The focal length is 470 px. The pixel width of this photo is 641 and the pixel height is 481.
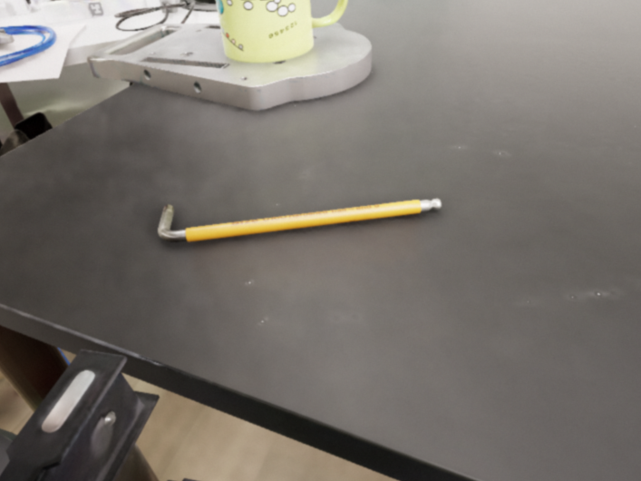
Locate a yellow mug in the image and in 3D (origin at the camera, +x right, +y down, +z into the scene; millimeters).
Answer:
(281,33), at (-34, -180, 403)

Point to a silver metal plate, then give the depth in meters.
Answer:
(154, 52), 0.464 meters

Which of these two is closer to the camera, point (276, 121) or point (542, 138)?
point (542, 138)

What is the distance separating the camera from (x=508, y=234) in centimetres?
24.6

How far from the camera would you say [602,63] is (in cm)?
42.3

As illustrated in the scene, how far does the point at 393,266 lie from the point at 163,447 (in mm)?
913

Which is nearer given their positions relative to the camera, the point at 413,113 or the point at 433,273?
the point at 433,273

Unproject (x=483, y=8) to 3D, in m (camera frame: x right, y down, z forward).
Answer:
(0.208, -0.295, 0.592)

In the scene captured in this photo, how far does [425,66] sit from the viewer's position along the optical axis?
1.459ft

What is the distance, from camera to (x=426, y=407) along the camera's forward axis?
0.173 m

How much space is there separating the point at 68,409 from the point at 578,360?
179 mm

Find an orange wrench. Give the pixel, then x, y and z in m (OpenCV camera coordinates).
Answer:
(196,231), at (-0.067, -0.005, 0.252)

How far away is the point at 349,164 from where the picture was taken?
31.2 cm

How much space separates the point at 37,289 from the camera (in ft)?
0.771

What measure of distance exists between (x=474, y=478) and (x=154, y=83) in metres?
0.420

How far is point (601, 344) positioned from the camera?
18.9 cm

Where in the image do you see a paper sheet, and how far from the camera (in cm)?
(53, 66), 61.4 cm

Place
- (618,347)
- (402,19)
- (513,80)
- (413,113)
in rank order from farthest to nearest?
(402,19), (513,80), (413,113), (618,347)

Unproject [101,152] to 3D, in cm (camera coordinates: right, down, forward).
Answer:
(-16.4, -6.6, 34.8)

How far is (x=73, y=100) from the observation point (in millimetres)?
1796

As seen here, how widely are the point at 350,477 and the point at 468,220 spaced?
0.789m
